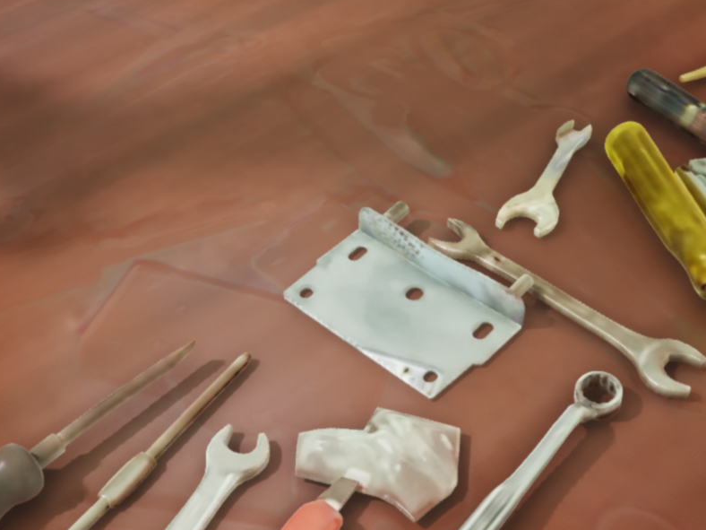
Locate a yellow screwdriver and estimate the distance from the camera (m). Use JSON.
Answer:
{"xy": [634, 156], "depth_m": 0.481}

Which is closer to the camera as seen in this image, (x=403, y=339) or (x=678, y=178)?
(x=403, y=339)

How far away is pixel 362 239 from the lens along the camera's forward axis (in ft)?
1.536

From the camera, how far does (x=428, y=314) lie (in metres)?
0.436

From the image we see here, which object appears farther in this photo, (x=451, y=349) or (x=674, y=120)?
(x=674, y=120)

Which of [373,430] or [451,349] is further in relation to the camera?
[451,349]

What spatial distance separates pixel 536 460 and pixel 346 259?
0.128 m

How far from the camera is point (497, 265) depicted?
452 mm

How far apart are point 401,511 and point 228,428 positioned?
0.070m

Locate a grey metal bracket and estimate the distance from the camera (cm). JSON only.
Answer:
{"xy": [355, 307], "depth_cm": 43.9}

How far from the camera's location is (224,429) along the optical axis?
39.2cm

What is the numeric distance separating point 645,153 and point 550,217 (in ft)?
0.166

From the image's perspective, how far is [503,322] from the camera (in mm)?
432

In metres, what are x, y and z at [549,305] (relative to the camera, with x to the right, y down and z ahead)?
(0.077, 0.016, 0.439)

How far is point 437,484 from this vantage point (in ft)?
1.223

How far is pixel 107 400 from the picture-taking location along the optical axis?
39.2 cm

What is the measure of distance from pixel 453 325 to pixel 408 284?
1.11 inches

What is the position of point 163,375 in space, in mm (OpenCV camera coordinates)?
(-70, 41, 406)

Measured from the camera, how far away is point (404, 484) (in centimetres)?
37.2
